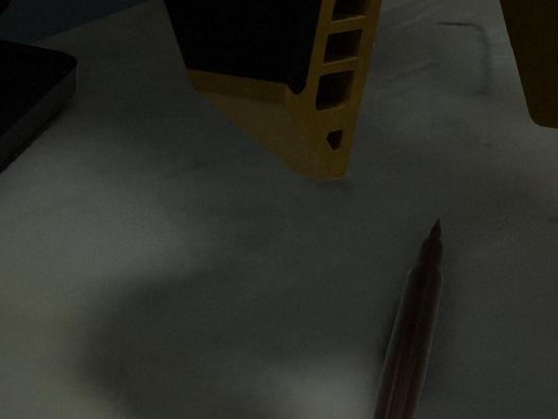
By my estimate, the point at (19, 94) is 33.9 inches from the camera.
Measured point to point, the point at (19, 94) and the brown pen seen at (399, 396) are 8.5 inches apart.
The point at (411, 418) is at a depth of 27.7 inches.
Of the point at (0, 9) and the brown pen seen at (399, 396), the lower depth value goes to the brown pen seen at (399, 396).
The range from the camera to the point at (35, 77) is 34.4 inches.
